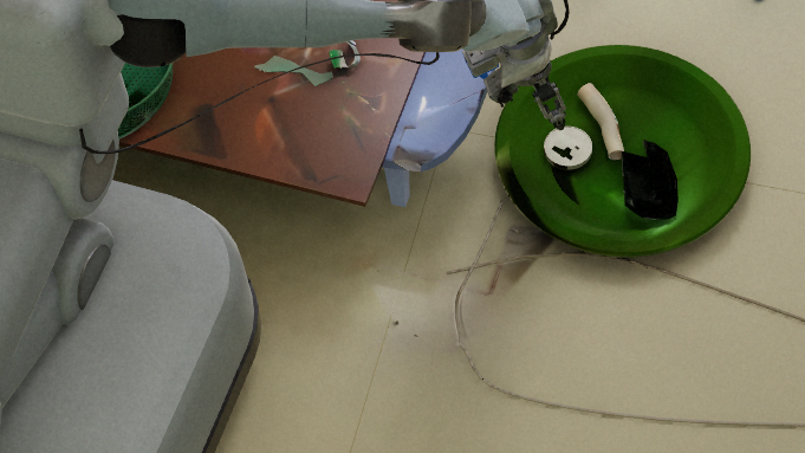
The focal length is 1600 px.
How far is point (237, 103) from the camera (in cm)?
254.9
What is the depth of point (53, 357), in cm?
221.4
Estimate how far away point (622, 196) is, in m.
2.631
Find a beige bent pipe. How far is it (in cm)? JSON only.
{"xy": [607, 120], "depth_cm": 268.3}
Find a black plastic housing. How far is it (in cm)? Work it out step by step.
Location: (657, 169)
Edges: (623, 181), (677, 178)
Apparent size = √((677 − 623)² + (181 − 178)²) = 54 px
Physical size ≈ 8.9 cm
Distance from the camera = focal length × physical size ÷ apparent size = 1600 × 8.9 ÷ 54 = 263.7 cm
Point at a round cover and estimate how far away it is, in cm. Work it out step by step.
Location: (579, 147)
Edges: (543, 148), (592, 148)
Apparent size = 592 − 543 = 49 px
Physical size ≈ 8.1 cm
Distance from the camera = focal length × physical size ÷ apparent size = 1600 × 8.1 ÷ 49 = 264.5 cm
